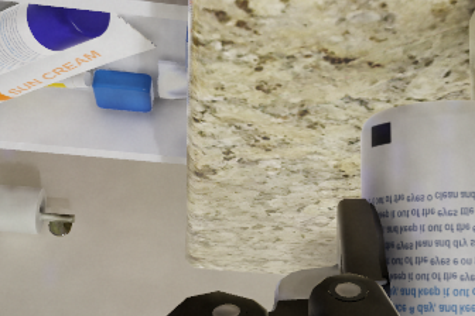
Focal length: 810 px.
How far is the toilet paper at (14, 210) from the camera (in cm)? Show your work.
Real size ≈ 9.7 cm
Endpoints: (13, 232), (17, 186)
Size in pixels = √((17 − 13)² + (232 − 186)²) = 46 px
Depth = focal length × real size ÷ size in pixels = 810 × 9.7 ÷ 46 = 170.8 cm
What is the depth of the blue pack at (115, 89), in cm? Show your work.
Real size ≈ 4.6 cm
Endpoints: (91, 87), (153, 93)
Size in pixels = √((153 − 91)² + (93 − 87)²) = 62 px
Depth = focal length × real size ÷ size in pixels = 810 × 4.6 ÷ 62 = 60.1 cm
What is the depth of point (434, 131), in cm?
15.4
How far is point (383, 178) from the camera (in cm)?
15.9
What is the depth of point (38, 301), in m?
1.74
